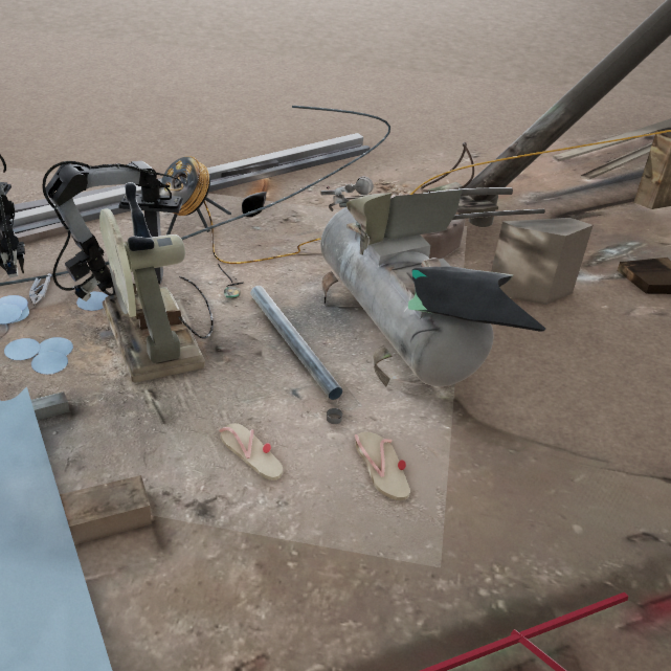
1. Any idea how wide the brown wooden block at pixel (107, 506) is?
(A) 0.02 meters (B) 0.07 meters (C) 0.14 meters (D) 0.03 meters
C
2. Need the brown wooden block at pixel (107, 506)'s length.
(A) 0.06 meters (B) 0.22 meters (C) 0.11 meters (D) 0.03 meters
B
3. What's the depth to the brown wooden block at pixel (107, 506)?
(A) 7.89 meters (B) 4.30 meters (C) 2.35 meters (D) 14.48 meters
C
